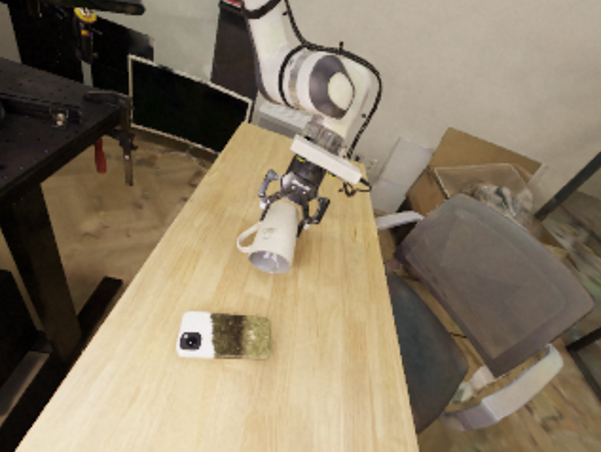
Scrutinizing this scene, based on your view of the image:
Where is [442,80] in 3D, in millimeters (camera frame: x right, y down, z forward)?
(879, -901, 1846)

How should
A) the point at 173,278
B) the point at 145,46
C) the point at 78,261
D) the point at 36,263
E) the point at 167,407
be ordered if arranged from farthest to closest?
the point at 145,46 > the point at 78,261 > the point at 36,263 > the point at 173,278 > the point at 167,407

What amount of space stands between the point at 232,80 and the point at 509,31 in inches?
64.82

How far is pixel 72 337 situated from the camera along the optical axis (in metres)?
0.912

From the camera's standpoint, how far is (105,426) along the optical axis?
36.1cm

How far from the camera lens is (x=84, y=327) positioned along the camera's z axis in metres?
0.992

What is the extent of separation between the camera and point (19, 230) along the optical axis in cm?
56.7

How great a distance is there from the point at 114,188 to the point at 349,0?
1.652 m

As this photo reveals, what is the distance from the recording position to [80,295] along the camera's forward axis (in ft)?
3.726

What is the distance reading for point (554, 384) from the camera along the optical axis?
1.595 m

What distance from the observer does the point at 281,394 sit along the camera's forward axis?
454 millimetres

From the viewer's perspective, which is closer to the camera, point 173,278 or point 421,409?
point 173,278

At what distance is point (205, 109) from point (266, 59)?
1.488m

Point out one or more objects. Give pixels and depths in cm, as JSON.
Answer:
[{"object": "office chair", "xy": [461, 270], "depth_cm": 96.4}, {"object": "white mug", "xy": [279, 234], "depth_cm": 55.8}, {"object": "monitor", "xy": [160, 109], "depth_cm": 186.4}]

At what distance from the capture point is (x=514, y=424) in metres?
1.335

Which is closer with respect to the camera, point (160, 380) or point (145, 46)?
point (160, 380)

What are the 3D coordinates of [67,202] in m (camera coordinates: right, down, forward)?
(-1.133, -0.115, 1.439)

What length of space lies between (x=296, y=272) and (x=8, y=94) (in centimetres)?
65.2
